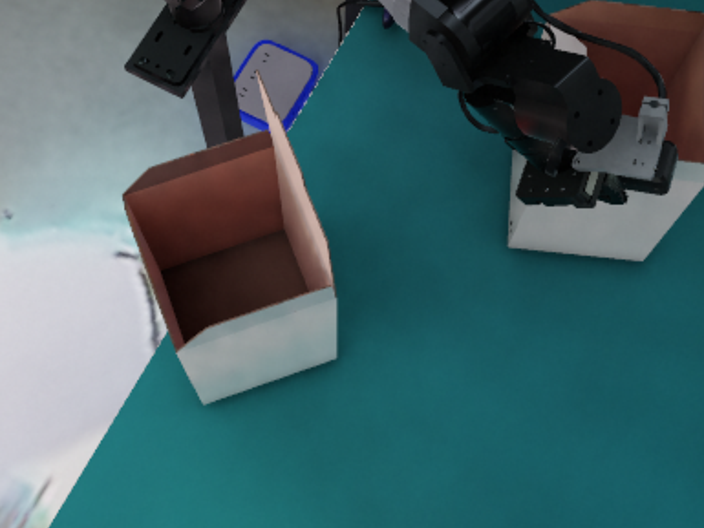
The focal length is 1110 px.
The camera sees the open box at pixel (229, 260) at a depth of 124.5 cm.
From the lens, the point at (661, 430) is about 119.6 cm away.
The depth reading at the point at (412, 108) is 131.5 cm.
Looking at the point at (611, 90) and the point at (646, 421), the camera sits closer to the point at (611, 90).
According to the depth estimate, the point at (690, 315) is 123.7 cm from the camera.
